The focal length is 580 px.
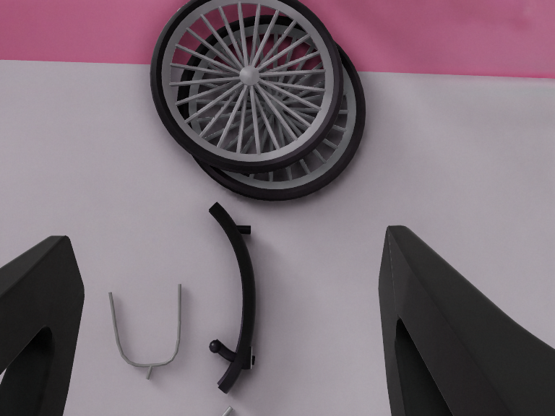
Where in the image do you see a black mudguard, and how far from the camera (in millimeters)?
(237, 365), 199 millimeters

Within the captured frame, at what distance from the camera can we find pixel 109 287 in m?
0.203

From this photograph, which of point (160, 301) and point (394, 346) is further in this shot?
point (160, 301)

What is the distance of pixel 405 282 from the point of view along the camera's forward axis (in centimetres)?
7.9

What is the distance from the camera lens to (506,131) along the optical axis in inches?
9.02

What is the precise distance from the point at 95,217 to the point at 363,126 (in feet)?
0.336

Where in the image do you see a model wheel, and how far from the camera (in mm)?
(324, 123), 210 mm

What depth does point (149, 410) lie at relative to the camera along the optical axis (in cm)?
20.0

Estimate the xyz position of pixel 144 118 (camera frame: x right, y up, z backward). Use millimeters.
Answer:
(-48, 32, -210)

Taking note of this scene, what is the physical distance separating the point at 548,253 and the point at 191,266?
137 millimetres

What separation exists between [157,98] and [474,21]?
0.129 metres

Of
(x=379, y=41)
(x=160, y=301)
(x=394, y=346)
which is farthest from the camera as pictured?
(x=379, y=41)

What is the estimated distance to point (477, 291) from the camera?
0.225 feet

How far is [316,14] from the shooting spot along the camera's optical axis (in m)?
0.224

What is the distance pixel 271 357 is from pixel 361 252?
0.165ft

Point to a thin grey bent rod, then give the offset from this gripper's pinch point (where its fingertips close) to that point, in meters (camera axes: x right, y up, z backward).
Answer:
(113, 313), offset (-0.048, -0.027, -0.102)

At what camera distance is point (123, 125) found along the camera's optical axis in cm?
20.9

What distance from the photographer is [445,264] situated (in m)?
0.076

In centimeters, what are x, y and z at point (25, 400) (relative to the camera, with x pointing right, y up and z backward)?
(-3.7, -2.8, -8.5)
